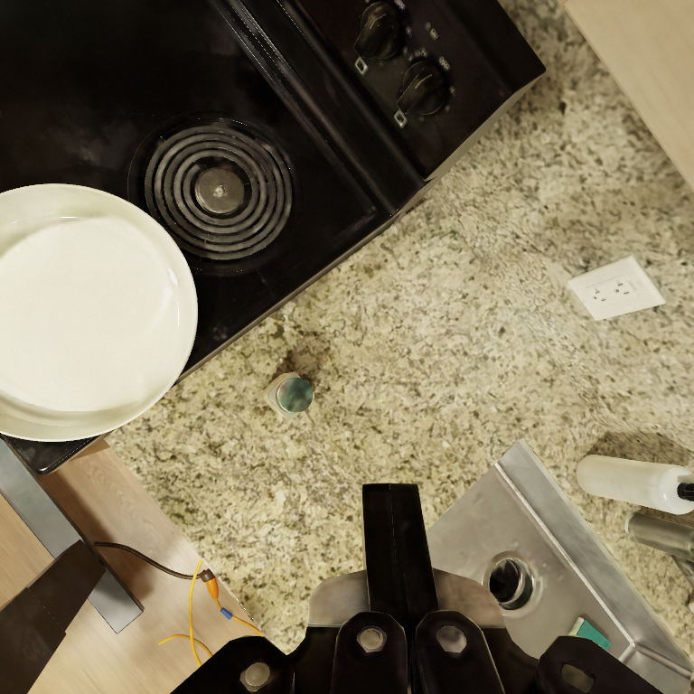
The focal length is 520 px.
Depth aside, aligning with the spot at pixel (688, 117) needs a move of 11.7 centimetres to the right and 9.3 centimetres up.
Getting the TCP in line with the spot at pixel (657, 95) takes 10.8 centimetres to the right and 10.1 centimetres up.
The axial distance from the jaws to the spot at pixel (688, 117) is 10.8 centimetres.
